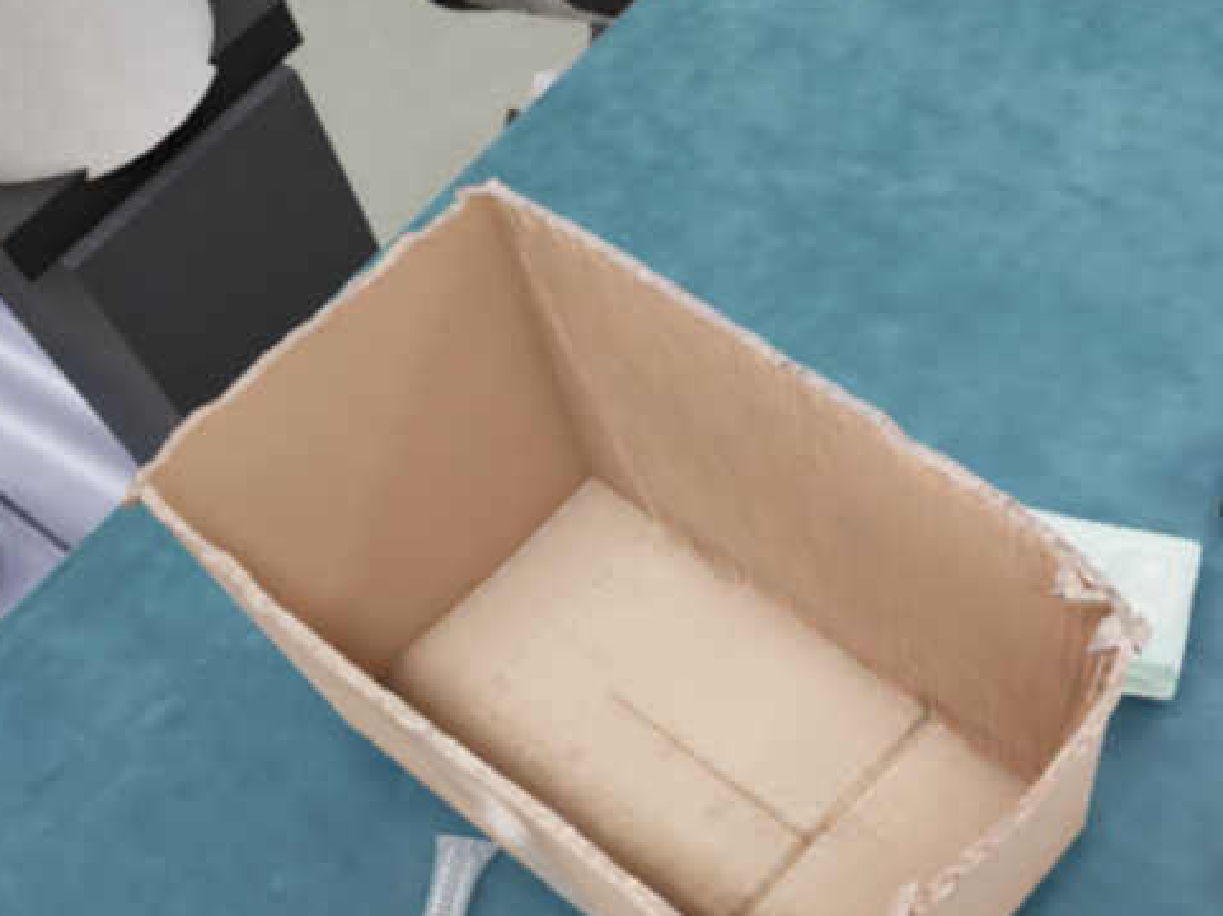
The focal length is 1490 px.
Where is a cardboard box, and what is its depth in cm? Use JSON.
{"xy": [530, 573], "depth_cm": 54.4}
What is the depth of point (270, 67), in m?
0.687
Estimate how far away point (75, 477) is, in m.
1.034
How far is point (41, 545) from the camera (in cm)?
76.1
